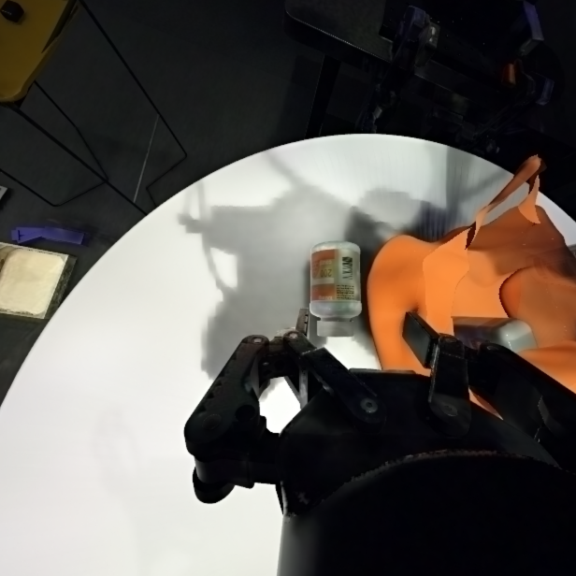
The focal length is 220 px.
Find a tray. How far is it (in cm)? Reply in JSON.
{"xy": [29, 271], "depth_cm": 105.7}
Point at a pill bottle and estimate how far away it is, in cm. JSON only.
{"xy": [336, 295], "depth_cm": 21.7}
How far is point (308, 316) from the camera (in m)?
0.148
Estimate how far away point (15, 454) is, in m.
0.199
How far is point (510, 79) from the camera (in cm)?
37.5
